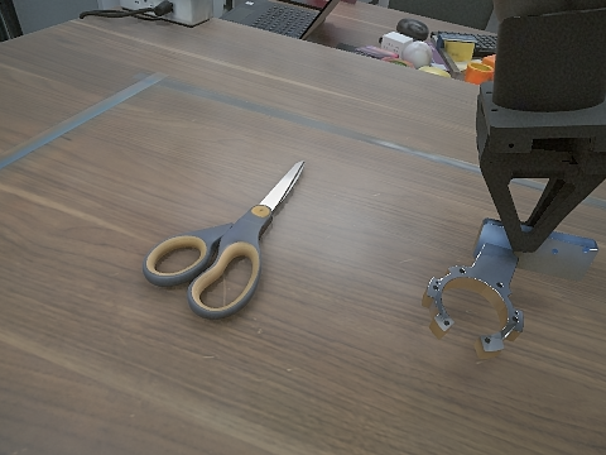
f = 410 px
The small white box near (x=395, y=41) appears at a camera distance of 89 centimetres.
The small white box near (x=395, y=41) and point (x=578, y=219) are 64 centimetres apart.
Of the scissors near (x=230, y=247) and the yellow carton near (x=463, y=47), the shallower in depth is the scissors.
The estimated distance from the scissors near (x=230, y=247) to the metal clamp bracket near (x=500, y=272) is 19 centimetres.
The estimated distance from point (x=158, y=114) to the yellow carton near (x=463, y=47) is 81 centimetres.
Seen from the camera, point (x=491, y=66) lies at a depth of 87 centimetres.
